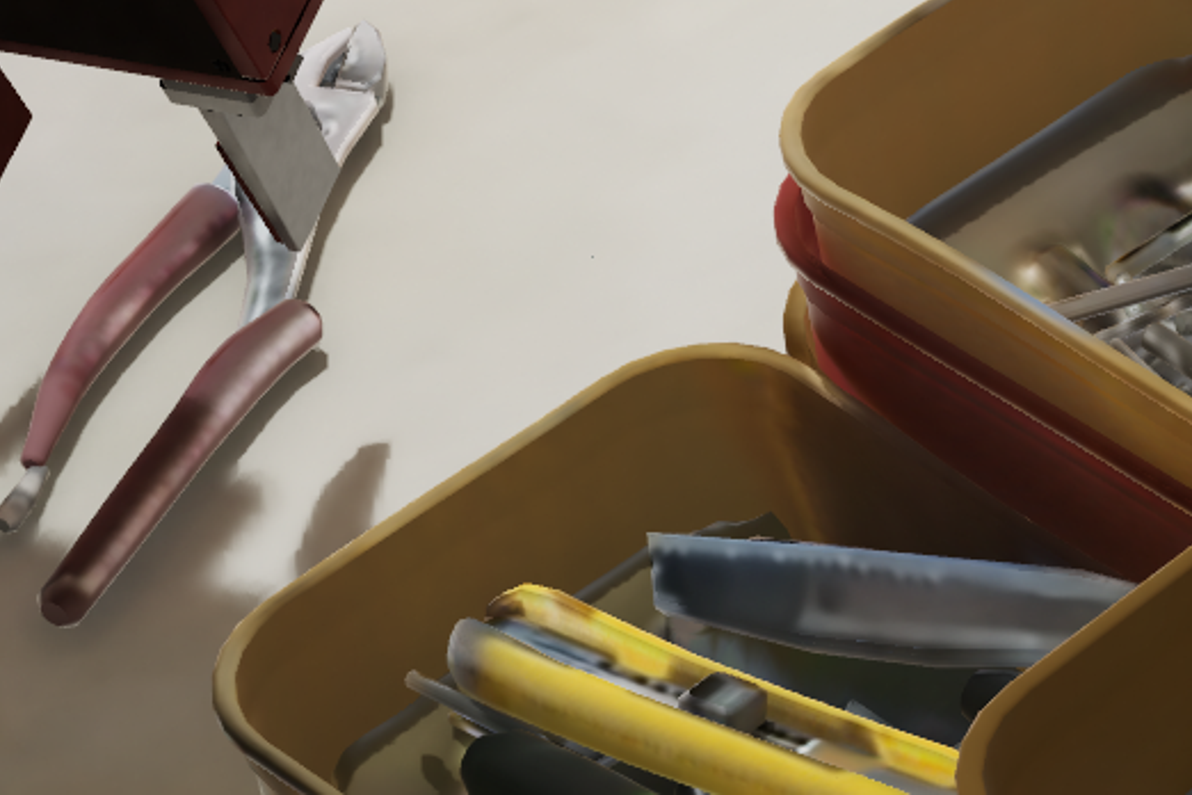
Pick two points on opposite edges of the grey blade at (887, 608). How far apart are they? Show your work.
Real size ≈ 2.3 cm
Endpoints: (883, 659), (893, 553)
Apparent size = √((893 - 883)² + (659 - 553)²) = 106 px
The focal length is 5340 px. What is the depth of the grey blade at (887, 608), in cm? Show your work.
Depth = focal length · real size / apparent size = 5340 · 2.3 / 106 = 115.9 cm
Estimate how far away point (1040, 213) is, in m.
1.226
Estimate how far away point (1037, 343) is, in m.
1.135
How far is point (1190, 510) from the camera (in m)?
1.105
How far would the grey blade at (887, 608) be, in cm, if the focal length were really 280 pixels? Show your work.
Depth = focal length · real size / apparent size = 280 · 2.3 / 106 = 6.1 cm
